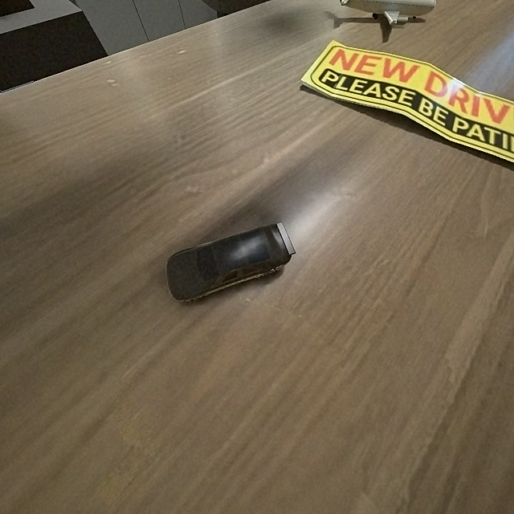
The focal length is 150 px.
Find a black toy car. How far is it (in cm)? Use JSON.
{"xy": [184, 272], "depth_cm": 8.1}
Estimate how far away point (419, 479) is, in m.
0.070
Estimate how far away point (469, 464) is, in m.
0.072
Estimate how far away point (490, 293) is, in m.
0.099
